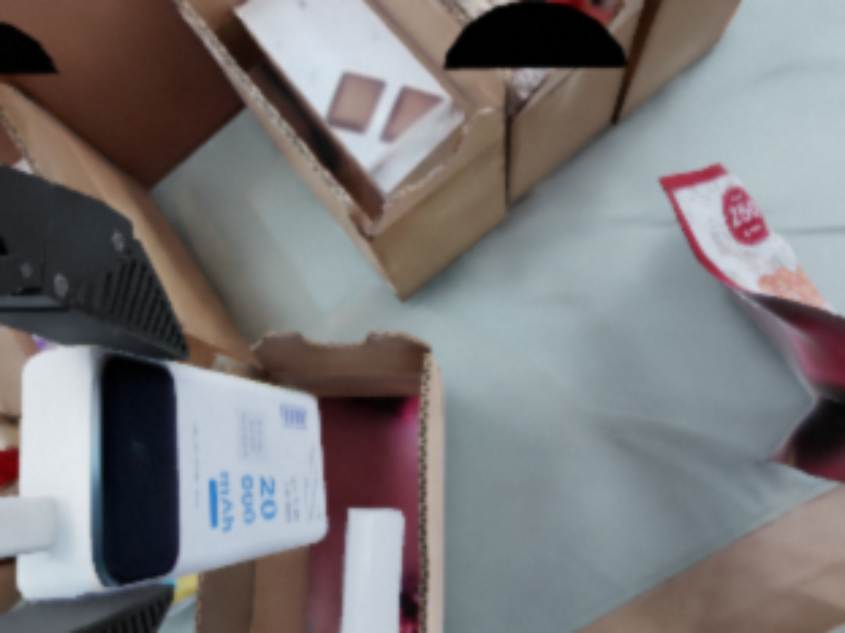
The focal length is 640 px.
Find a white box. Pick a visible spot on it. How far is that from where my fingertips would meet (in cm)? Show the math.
Where the fingertips would meet: pixel (147, 468), depth: about 20.0 cm
White box: pixel (392, 134), depth: about 40.9 cm
Ahead = object depth - fingertip depth = 40.9 - 20.0 = 20.9 cm
Right of the fingertips: about 8.2 cm
Down from the fingertips: about -17.4 cm
Distance = sqrt(ahead^2 + right^2 + down^2) = sqrt(20.9^2 + 8.2^2 + (-17.4)^2) = 28.4 cm
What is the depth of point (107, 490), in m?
0.167
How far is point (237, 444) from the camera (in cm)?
23.0
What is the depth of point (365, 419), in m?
0.523
